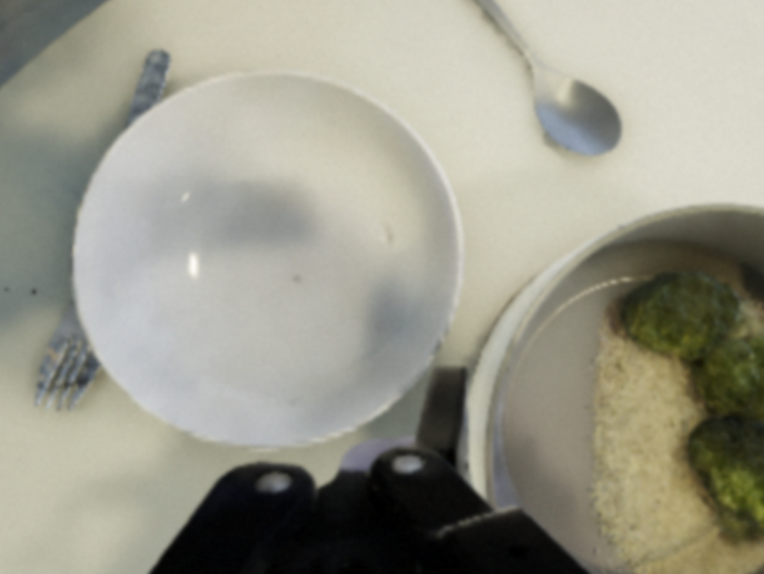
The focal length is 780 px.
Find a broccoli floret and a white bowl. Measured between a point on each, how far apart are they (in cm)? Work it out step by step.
Broccoli floret: pixel (697, 302), depth ≈ 39.0 cm
White bowl: pixel (224, 254), depth ≈ 40.7 cm
Gap in the image plane ≈ 24.3 cm
Depth gap = 40.7 − 39.0 = 1.7 cm
Straight-line distance = √(gap in the image plane² + depth gap²) = √(24.3² + 1.7²) = 24.4 cm
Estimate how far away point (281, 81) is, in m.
0.382
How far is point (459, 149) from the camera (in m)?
0.438
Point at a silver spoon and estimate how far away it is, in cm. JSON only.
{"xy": [569, 116], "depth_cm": 44.5}
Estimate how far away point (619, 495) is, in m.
0.398
